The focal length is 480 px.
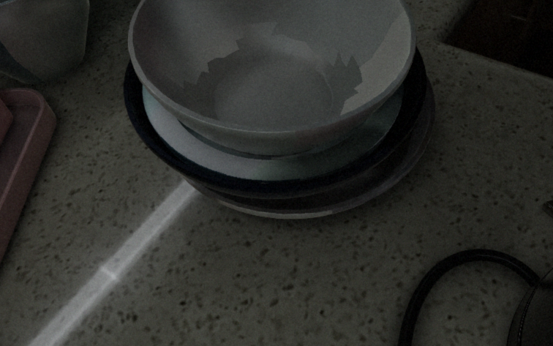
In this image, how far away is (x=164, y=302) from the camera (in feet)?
0.87

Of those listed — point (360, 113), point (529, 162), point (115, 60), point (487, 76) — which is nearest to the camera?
point (360, 113)

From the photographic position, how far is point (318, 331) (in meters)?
0.25

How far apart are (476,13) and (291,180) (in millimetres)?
491

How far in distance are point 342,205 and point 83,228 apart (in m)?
0.16

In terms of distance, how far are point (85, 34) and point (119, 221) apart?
16.9 centimetres

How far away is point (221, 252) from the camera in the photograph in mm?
281

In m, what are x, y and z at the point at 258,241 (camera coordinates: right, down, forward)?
(-0.011, 0.040, 0.283)

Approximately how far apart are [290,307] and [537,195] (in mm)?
161

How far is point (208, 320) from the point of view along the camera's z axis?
257 millimetres

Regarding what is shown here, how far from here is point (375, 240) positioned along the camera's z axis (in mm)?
278

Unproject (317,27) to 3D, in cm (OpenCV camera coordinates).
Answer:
(2.7, -9.5, 31.4)

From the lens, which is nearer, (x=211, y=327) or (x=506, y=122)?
(x=211, y=327)

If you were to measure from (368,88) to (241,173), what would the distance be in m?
0.09

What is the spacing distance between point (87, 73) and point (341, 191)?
0.768 feet

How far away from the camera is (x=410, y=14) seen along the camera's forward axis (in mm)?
259

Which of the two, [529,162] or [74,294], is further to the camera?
[529,162]

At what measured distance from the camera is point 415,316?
240 mm

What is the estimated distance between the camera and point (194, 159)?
25.2 cm

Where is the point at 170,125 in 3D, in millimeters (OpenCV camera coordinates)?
(-59, -26, 267)

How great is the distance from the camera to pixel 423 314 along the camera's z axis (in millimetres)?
250

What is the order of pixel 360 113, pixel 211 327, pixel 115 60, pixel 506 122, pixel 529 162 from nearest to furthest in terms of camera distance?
pixel 360 113 < pixel 211 327 < pixel 529 162 < pixel 506 122 < pixel 115 60

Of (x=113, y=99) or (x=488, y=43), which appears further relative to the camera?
(x=488, y=43)
